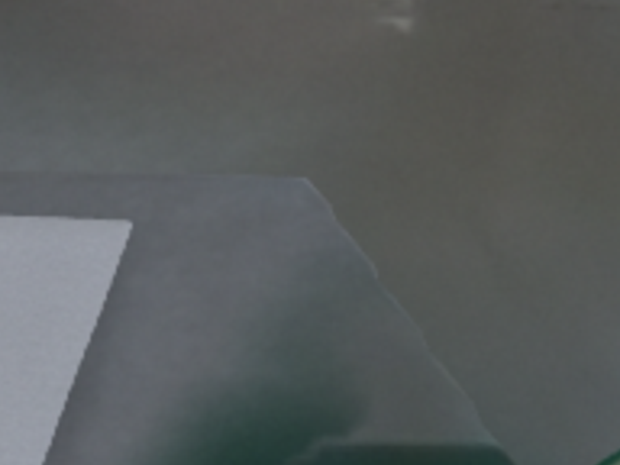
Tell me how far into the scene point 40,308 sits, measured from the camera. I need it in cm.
about 113.0 cm
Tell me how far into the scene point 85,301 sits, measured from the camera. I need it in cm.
about 113.0 cm
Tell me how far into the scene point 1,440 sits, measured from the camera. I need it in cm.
about 104.1 cm
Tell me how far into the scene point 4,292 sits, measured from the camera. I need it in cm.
about 114.6 cm
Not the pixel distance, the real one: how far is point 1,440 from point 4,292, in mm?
about 139 mm
